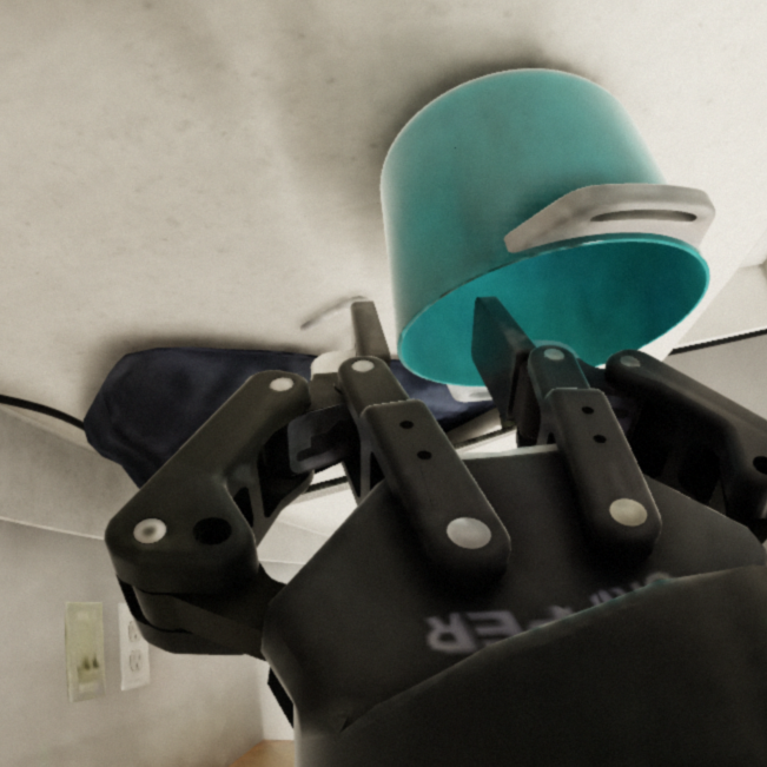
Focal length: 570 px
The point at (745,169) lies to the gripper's right.
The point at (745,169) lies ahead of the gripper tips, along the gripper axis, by 8 centimetres.
